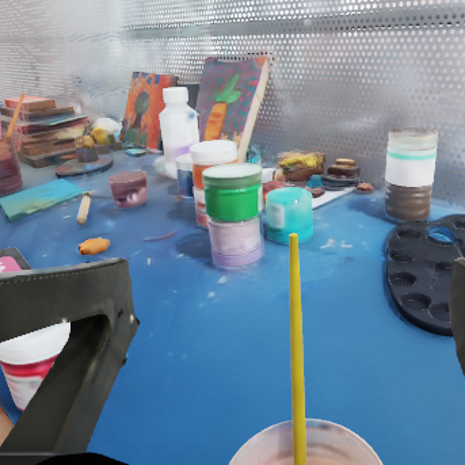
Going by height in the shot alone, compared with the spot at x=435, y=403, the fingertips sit higher.
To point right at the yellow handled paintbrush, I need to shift 0 mm right and 86 mm down.
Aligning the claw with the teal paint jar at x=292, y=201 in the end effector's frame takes 7 mm left and 111 mm down.
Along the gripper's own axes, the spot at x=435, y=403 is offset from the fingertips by 97 mm right, 179 mm down and 166 mm forward.
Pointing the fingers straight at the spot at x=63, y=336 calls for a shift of 156 mm left and 127 mm down.
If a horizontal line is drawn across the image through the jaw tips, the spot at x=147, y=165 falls above it.
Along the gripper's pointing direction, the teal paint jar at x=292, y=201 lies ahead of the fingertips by 427 mm.
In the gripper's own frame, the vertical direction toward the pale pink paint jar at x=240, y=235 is down.
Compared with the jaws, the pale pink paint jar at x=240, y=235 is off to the left.
